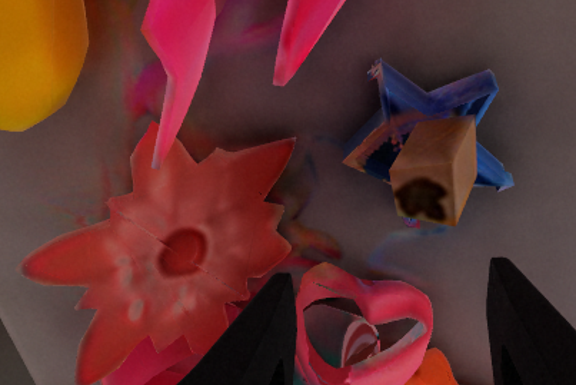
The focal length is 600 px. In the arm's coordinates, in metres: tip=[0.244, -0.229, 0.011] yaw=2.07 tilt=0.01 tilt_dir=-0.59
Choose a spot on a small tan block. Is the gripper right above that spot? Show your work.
Small tan block: pixel (438, 161)
Going straight down, the gripper lands at: (390, 131)
Offset right in the picture ~ 0.011 m
Offset up in the picture ~ 0.007 m (as if seen from straight overhead; perspective puts the point's pixel below the landing spot)
Picture right, in the arm's axes = (cos(yaw), sin(yaw)) = (cos(2.07), sin(2.07)) = (-0.479, 0.878)
Picture up, in the arm's axes = (-sin(yaw), cos(yaw)) = (-0.878, -0.479)
Move = offset right * picture right + offset up * picture up = 0.011 * (-0.479, 0.878) + 0.007 * (-0.878, -0.479) = (-0.011, 0.006) m
Goal = tip + move = (0.244, -0.229) + (-0.011, 0.006) = (0.233, -0.223) m
Distance to move = sqrt((-0.011)**2 + 0.006**2) = 0.013 m
Lined up (within 0.02 m)? 0.013 < 0.02, so yes
